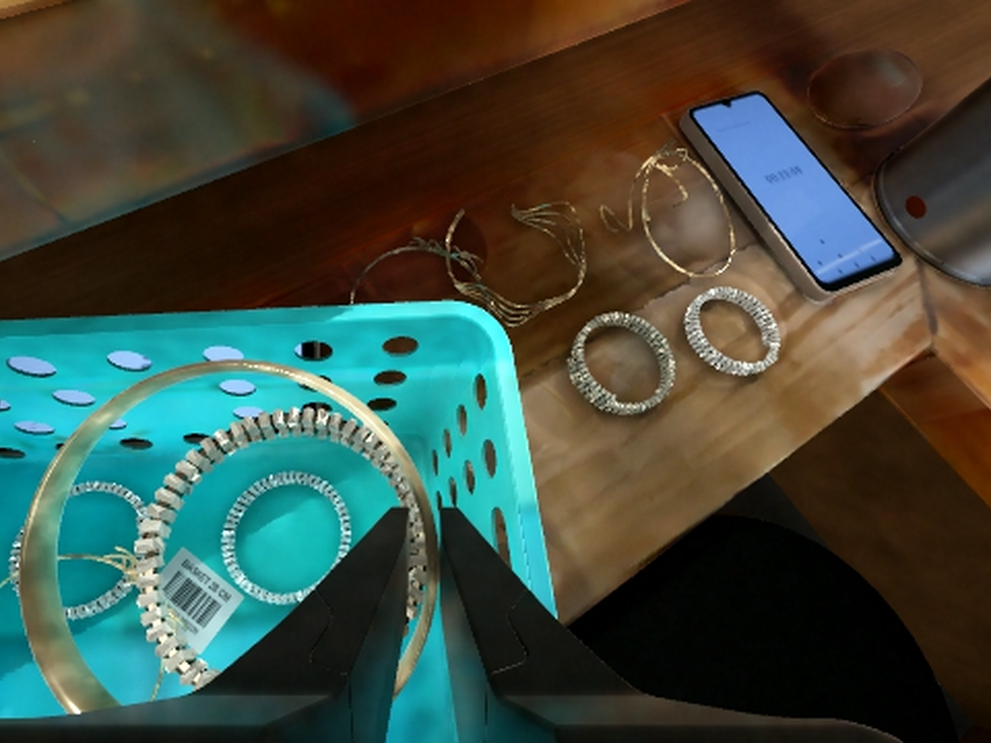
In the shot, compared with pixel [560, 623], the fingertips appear higher.
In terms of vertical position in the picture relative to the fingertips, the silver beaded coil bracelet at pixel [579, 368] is further up.
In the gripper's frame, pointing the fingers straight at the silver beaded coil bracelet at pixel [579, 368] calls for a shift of 9 cm right and 2 cm down.
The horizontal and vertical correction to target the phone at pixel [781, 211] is 26 cm right and 7 cm up.
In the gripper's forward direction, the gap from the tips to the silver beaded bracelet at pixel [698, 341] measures 21 cm.
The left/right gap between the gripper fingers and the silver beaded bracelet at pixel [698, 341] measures 17 cm right.
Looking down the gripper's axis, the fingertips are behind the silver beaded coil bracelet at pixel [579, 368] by 19 cm.
